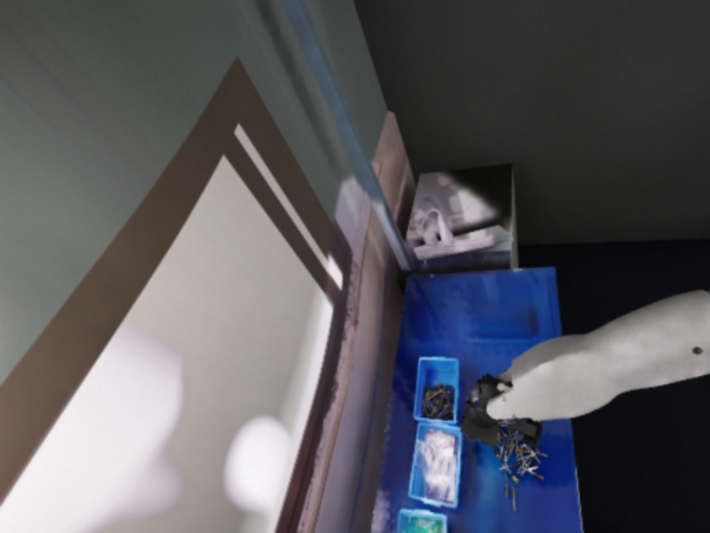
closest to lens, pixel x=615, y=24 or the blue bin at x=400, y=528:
The blue bin at x=400, y=528.
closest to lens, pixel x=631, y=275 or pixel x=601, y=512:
Pixel x=601, y=512.
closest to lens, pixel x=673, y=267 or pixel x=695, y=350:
Pixel x=695, y=350.
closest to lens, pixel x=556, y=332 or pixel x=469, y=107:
Pixel x=556, y=332.
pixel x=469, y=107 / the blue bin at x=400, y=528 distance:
1.362 m.
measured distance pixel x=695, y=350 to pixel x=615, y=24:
1.101 m.
